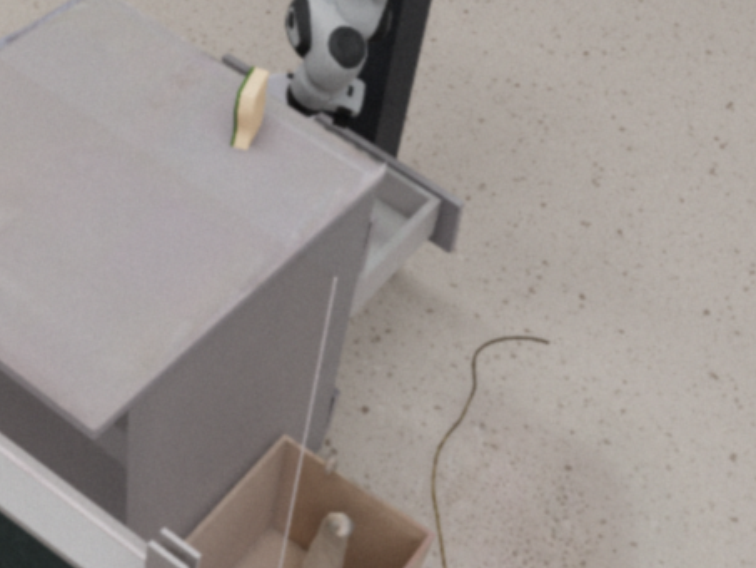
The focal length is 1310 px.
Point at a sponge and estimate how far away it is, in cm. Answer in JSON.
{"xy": [246, 116], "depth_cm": 199.4}
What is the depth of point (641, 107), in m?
3.637
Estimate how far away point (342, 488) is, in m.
2.323
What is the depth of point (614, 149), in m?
3.498
